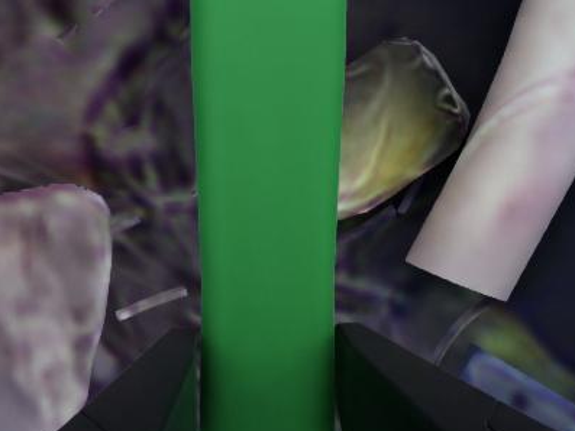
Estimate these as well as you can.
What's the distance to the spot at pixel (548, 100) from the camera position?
Approx. 0.233 m.

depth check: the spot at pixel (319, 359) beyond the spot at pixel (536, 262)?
No.

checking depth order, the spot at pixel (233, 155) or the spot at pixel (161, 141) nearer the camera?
The spot at pixel (233, 155).

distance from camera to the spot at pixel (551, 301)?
Approx. 0.268 m.

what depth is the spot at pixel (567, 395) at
Approx. 0.260 m.

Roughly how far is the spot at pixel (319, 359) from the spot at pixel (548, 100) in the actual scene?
Approx. 0.164 m.

